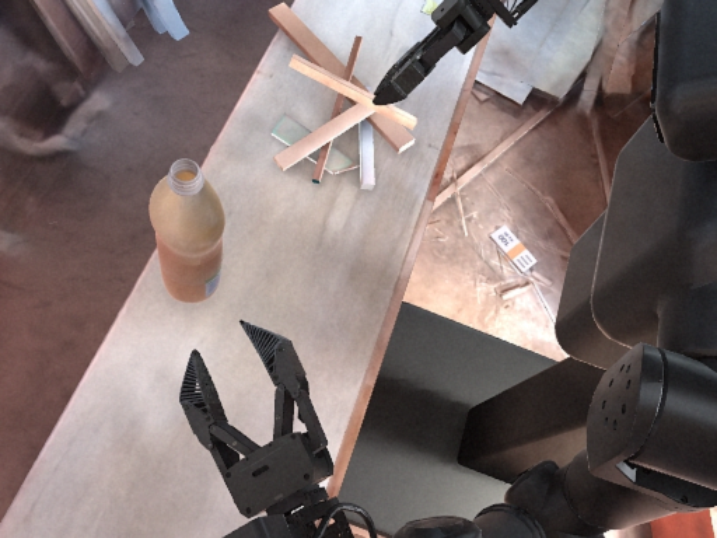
What's the spatial distance between the white stick at (366, 164) and the wooden stick at (304, 147)?

Around 0.110 m.

What's the spatial distance between pixel (695, 45) and the short lath at (303, 67)?

Around 0.505 m.

What's the spatial distance between the wooden strip at (329, 59) and the small rectangular packet at (525, 259)?

Around 1.303 m.

What's the spatial distance between pixel (415, 439) and pixel (93, 460)?

Around 0.882 m.

